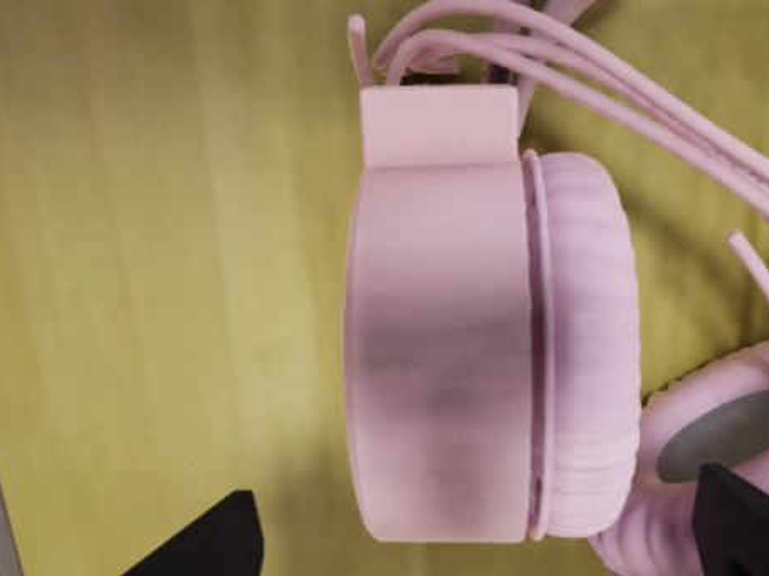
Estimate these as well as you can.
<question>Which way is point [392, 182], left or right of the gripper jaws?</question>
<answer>Left.</answer>
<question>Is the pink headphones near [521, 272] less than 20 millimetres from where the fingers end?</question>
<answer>No.</answer>
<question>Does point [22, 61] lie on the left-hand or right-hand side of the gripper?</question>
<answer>Left.</answer>
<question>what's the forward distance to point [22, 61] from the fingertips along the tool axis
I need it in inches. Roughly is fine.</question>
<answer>4 inches.</answer>
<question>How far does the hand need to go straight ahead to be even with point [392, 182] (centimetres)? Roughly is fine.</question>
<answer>4 centimetres.</answer>
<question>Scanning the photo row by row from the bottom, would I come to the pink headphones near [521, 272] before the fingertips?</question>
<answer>No.</answer>
